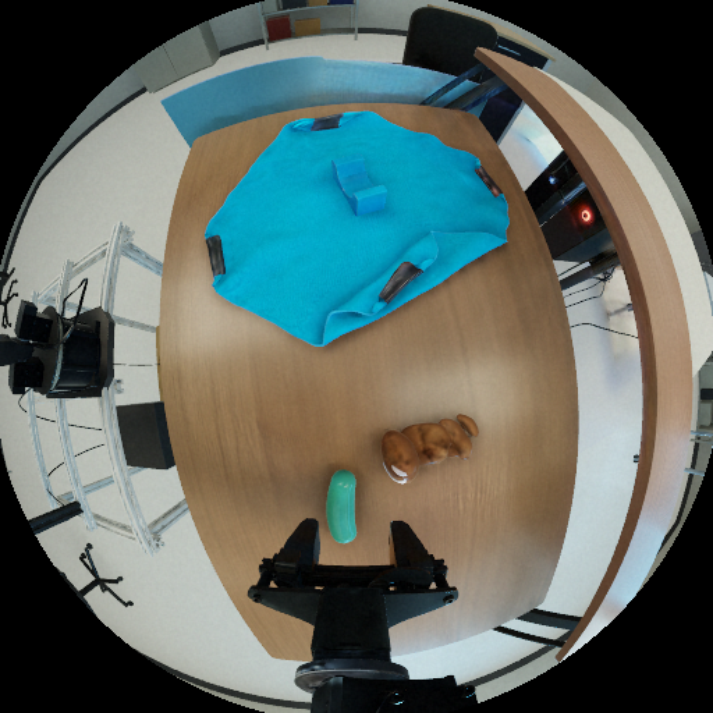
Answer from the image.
To get the tool pointing straight at the blue block at (355, 183), which way do I go and by how much? In centimetres, please. Right 0 cm / up 29 cm.
If I want the jaws centered on the blue cloth at (329, 268) vertically in the wrist view, how far up or down do I go? In centimetres, please. Up 20 cm.
From the wrist cam's point of view, where is the point at (236, 407) relative to the gripper's aim, horizontally and vertically? In centimetres, please. Left 10 cm / up 8 cm.
the move, not forward, that aims the claw at the point at (327, 163)? In centimetres, please. Left 3 cm / up 33 cm.
In this image, is the green toy cucumber at (346, 520) less than 6 cm from the tips of the fingers? Return a boolean. True
Looking at the image, is the blue cloth at (329, 268) situated on the gripper's left or right? Left.
right shift needed to reach the point at (528, 556)? Return a boolean. True
State the up/down offset of the point at (528, 556) from the gripper's pointing line in the end effector's frame. In centimetres, please. Down 13 cm.
